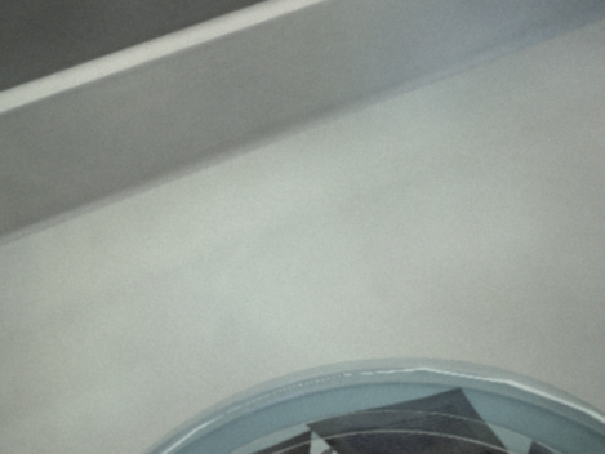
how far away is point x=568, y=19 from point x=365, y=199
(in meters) 0.240 metres
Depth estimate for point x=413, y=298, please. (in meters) 0.556 metres
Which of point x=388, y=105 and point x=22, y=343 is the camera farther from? point x=388, y=105
